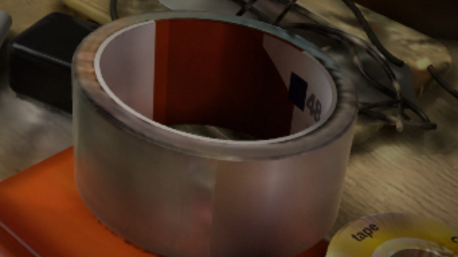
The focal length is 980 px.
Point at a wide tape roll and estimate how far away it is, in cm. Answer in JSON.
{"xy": [229, 224], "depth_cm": 33.7}
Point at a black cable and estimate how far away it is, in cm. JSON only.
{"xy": [427, 125], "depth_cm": 46.7}
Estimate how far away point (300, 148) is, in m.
0.33
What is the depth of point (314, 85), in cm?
37.7
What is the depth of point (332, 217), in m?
0.37
